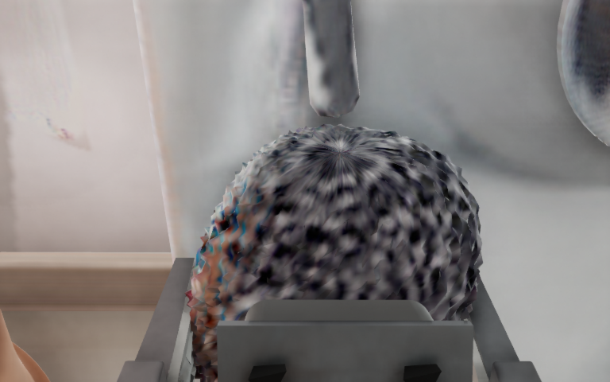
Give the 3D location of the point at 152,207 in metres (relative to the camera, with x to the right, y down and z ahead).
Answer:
(-0.097, 0.010, 0.460)

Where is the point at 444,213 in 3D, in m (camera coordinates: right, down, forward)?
(0.025, 0.004, 0.132)

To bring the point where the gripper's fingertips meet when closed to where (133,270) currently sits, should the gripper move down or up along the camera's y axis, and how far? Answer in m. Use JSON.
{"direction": "down", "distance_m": 0.030}

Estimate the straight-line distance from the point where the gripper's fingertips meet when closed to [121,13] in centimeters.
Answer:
25.1

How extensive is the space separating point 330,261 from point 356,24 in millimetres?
53

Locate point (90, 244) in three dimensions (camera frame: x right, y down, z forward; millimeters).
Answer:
(-141, 35, 480)

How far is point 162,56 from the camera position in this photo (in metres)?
0.16

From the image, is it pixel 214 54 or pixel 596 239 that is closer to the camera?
pixel 214 54

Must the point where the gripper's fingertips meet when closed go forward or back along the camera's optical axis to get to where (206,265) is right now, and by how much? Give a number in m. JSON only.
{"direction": "back", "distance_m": 0.022}

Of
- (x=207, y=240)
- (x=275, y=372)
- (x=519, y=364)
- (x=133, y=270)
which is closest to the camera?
(x=275, y=372)

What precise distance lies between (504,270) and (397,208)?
8.7 cm

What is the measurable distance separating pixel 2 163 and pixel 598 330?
0.35 meters

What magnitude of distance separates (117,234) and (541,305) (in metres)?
0.32

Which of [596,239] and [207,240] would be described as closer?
[207,240]

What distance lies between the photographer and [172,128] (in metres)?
0.17

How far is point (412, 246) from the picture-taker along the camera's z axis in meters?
0.13

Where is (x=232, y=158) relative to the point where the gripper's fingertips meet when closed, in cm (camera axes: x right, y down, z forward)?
(-2.2, -3.1, 0.5)

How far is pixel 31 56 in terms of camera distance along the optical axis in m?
0.39

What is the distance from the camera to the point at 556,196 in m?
0.19

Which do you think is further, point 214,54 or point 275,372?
point 214,54

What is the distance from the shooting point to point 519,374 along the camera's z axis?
0.13 meters

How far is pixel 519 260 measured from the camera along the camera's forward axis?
201 mm

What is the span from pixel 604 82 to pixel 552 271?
0.259 ft

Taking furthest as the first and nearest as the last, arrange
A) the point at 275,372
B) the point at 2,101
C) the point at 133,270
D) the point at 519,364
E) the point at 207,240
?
the point at 133,270 > the point at 2,101 > the point at 207,240 > the point at 519,364 > the point at 275,372

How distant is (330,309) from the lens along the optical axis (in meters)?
0.09

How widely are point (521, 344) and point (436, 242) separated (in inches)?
4.41

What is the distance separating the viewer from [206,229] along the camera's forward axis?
15.8 cm
